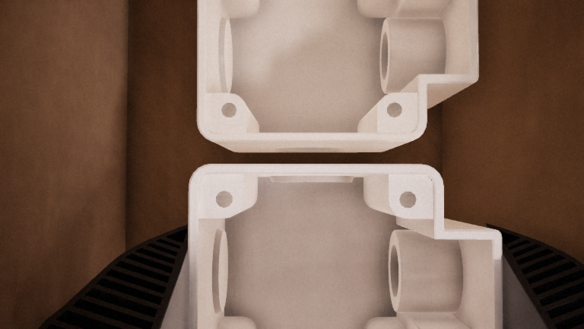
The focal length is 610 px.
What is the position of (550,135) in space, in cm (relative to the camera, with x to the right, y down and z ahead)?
(6.9, -0.8, 16.4)

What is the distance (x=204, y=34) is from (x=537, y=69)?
0.090 m

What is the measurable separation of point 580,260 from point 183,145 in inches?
4.83

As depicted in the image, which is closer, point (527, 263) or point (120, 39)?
point (527, 263)

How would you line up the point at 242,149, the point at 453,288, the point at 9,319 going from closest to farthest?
1. the point at 9,319
2. the point at 453,288
3. the point at 242,149

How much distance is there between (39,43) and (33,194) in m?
0.033

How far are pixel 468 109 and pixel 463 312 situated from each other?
0.217 ft

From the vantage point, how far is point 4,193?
11.7 centimetres

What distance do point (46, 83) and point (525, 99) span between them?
12.5 cm

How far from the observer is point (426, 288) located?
0.516 ft

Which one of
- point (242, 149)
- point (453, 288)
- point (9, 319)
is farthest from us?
point (242, 149)

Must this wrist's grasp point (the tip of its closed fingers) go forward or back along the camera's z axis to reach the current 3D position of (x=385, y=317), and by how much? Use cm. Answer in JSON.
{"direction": "forward", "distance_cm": 2.4}

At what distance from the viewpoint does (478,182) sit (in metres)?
0.187

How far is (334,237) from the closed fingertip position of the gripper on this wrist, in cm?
2.5

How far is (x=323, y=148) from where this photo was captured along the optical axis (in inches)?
7.60

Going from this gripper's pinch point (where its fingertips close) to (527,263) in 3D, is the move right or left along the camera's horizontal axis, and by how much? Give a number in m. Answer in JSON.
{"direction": "right", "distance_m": 0.038}

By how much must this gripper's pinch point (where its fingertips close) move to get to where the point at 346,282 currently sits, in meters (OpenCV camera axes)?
(0.005, 0.014, 0.025)

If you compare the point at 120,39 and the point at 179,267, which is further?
the point at 120,39

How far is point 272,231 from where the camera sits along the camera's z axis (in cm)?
18.5

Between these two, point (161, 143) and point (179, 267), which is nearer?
point (179, 267)

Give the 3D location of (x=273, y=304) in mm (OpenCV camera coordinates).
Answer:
(-6, 42, 184)

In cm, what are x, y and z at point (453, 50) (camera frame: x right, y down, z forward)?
(4.3, -3.1, 16.5)

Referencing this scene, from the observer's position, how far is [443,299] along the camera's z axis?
6.24 inches

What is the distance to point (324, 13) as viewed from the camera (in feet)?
0.660

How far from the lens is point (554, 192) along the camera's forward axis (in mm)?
162

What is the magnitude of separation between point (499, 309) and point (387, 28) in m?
0.086

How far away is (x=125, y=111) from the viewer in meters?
0.201
